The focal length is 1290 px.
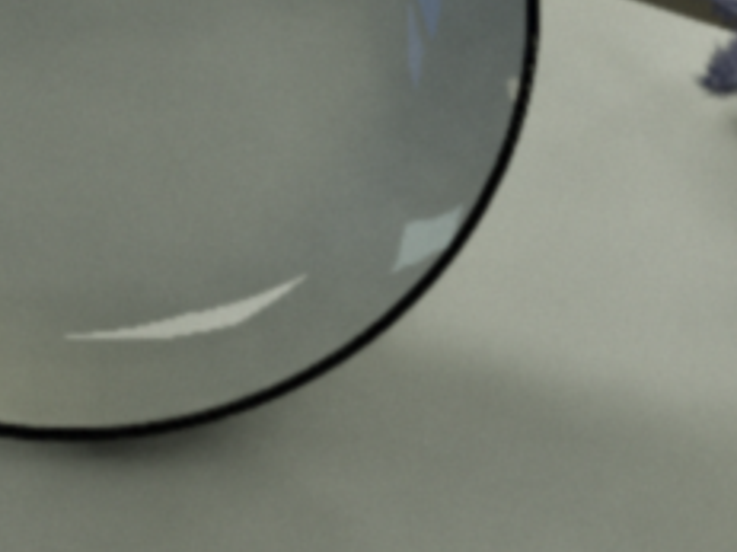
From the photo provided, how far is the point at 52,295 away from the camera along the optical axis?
0.867ft

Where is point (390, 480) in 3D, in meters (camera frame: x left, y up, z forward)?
(-0.004, -0.040, 0.254)

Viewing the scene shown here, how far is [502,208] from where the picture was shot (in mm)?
419

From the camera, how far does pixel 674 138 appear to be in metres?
0.554

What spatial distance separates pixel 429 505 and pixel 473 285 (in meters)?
0.115

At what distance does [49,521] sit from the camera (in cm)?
22.0

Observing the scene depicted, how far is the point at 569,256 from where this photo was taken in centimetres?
39.1

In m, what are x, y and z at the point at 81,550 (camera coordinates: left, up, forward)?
(0.047, -0.045, 0.215)

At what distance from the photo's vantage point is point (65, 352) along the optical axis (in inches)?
10.15

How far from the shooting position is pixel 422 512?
246 millimetres

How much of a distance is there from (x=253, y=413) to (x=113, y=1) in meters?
0.093

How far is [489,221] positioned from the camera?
405mm

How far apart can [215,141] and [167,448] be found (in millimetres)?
67

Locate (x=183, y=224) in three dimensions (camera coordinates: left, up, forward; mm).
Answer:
(39, 11, 271)

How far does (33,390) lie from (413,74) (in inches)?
4.07

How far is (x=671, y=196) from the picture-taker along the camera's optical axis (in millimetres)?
474
